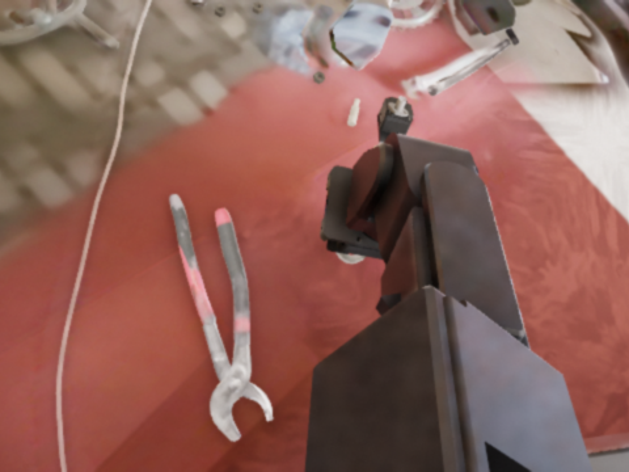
Tell me the distance from the camera to the spot at 367,463. Roughly is fine. Don't use digits.
Twenty-four centimetres.
Camera-to-spot at 393,138 range? Roughly is fine. Don't use digits.
Forty-six centimetres.
Which is the closer of the two, the spot at 396,216 or the bicycle crankset located at 370,19?
The spot at 396,216.
Compare the depth of the spot at 507,28 and the brake caliper located at 39,22; which is closer to the camera?
The brake caliper located at 39,22.
Estimate depth: the spot at 228,272. Roughly is fine. Don't use digits.
Sixty-one centimetres.
